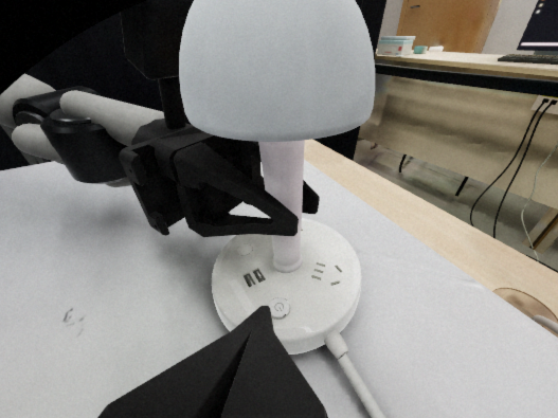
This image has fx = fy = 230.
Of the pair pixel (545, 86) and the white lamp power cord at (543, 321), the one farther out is pixel (545, 86).
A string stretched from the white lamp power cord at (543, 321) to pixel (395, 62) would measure 154 centimetres.
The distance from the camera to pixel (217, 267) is 19 centimetres.
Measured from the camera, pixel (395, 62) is 129 centimetres away.
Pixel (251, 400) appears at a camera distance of 5 centimetres.
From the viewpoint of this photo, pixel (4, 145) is 106 centimetres away.
